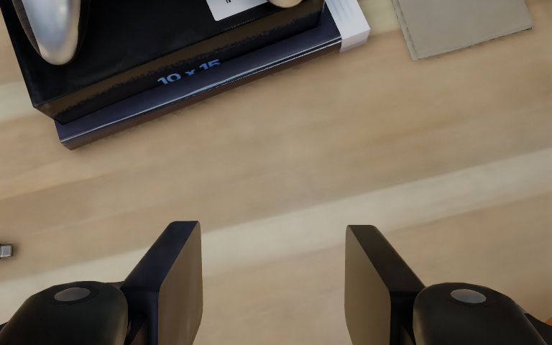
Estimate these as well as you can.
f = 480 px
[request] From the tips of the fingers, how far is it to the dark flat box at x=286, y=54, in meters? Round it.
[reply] 0.22 m
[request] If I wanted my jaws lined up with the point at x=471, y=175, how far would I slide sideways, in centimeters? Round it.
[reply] Right: 12 cm
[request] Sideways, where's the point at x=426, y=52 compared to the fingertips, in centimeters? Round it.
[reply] Right: 10 cm
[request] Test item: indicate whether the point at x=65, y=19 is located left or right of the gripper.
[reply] Left
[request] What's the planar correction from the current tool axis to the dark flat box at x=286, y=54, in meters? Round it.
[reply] Right: 0.01 m, up: 0.06 m
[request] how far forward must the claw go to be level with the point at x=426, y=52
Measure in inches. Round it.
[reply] 9 in
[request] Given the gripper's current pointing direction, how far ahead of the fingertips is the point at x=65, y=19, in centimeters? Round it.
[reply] 14 cm
